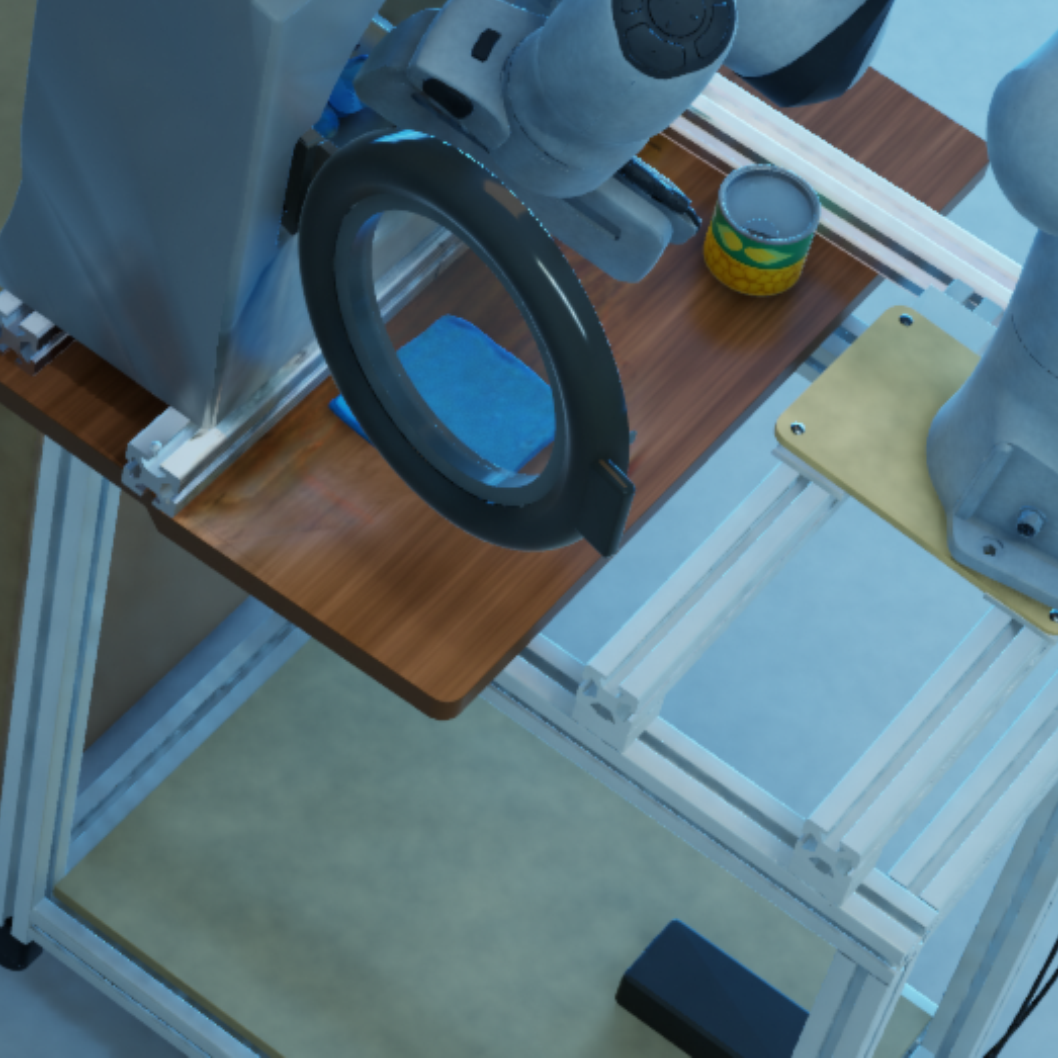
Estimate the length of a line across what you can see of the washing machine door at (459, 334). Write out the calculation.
Actual size ≈ 24.4 cm
Endpoints: (360, 136), (564, 545)
Apparent size = √((564 - 360)² + (545 - 136)²) = 457 px
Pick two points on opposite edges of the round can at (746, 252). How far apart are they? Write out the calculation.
Actual size ≈ 6.2 cm
Endpoints: (706, 240), (800, 269)
Apparent size = √((800 - 706)² + (269 - 240)²) = 98 px
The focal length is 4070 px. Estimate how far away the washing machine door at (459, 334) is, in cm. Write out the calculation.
Depth = focal length × actual size / apparent size = 4070 × 24.4 / 457 = 217.3 cm
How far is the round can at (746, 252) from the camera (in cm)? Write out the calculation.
Depth = focal length × actual size / apparent size = 4070 × 6.2 / 98 = 257.5 cm
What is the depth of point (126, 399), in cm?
241.2
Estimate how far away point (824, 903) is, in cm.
232.5
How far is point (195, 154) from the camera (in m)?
2.20
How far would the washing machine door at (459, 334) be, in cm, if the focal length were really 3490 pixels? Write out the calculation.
Depth = focal length × actual size / apparent size = 3490 × 24.4 / 457 = 186.3 cm
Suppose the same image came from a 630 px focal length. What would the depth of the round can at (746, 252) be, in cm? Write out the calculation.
Depth = focal length × actual size / apparent size = 630 × 6.2 / 98 = 39.9 cm
